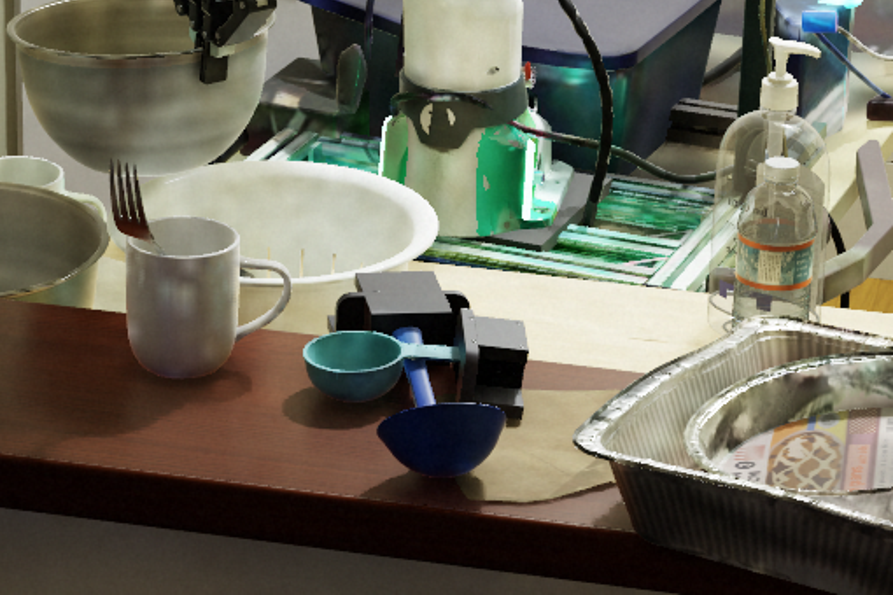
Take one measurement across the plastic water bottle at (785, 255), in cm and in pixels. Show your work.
Real size: about 6.1 cm
Opposite edges: (737, 253), (812, 257)
Size in pixels = sqrt((812 - 737)^2 + (257 - 253)^2) = 75 px
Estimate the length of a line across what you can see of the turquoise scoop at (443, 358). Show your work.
Real size: about 15.8 cm
Opposite edges: (306, 345), (525, 367)
Size in pixels = sqrt((525 - 306)^2 + (367 - 345)^2) = 220 px
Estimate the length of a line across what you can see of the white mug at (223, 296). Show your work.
Real size: about 11.9 cm
Opposite edges: (126, 296), (290, 296)
Size in pixels = 290 - 126 = 164 px
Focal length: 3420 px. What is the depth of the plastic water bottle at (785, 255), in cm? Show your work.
Depth = focal length * real size / size in pixels = 3420 * 6.1 / 75 = 278.2 cm
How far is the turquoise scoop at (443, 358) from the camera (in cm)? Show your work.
Depth = focal length * real size / size in pixels = 3420 * 15.8 / 220 = 245.6 cm
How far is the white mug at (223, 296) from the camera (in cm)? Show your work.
Depth = focal length * real size / size in pixels = 3420 * 11.9 / 164 = 248.2 cm
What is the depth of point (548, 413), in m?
2.405
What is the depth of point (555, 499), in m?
2.285
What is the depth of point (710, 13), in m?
3.585
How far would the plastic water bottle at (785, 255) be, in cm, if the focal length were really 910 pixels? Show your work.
Depth = focal length * real size / size in pixels = 910 * 6.1 / 75 = 74.0 cm
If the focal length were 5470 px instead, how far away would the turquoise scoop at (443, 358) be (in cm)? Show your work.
Depth = focal length * real size / size in pixels = 5470 * 15.8 / 220 = 392.8 cm
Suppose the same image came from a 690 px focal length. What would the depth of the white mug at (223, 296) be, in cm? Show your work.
Depth = focal length * real size / size in pixels = 690 * 11.9 / 164 = 50.1 cm
